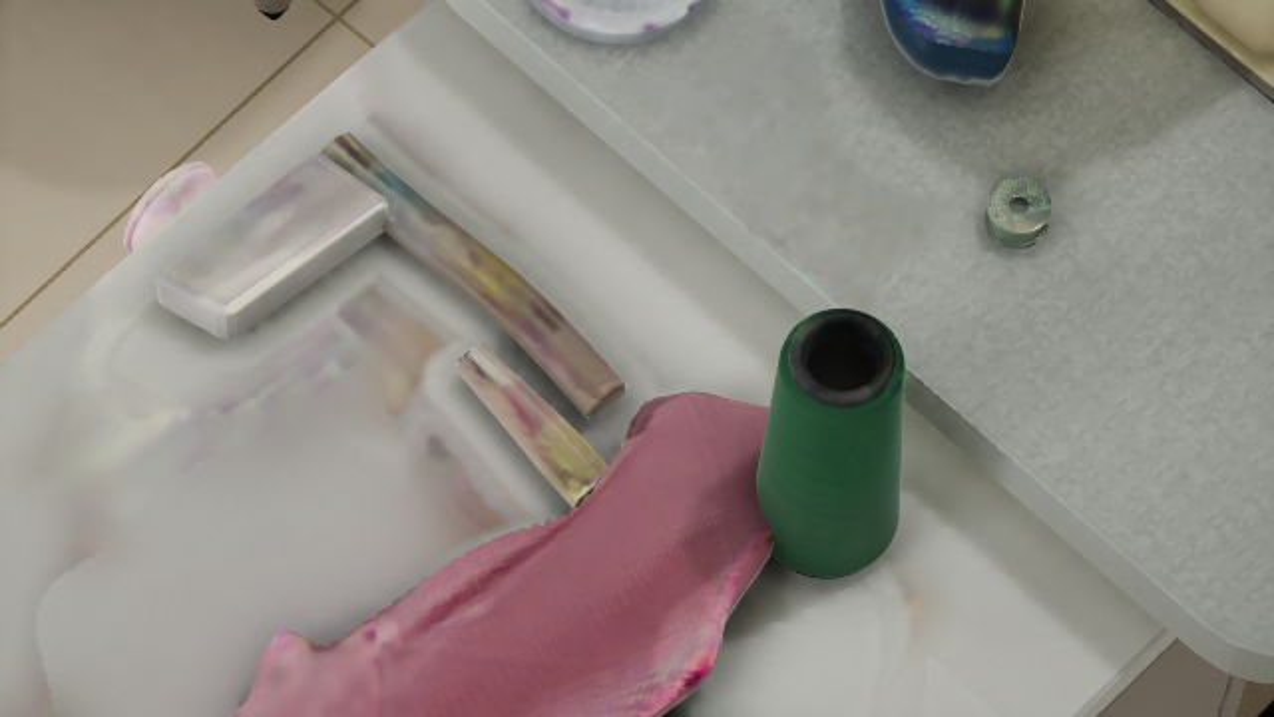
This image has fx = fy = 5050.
Q: For a 0.02 meters opening, is the green thread cone narrow enough?
A: no
Q: Report the depth value at the long thin brownish bar at x=442, y=245. A rough figure will do.
A: 1.6 meters
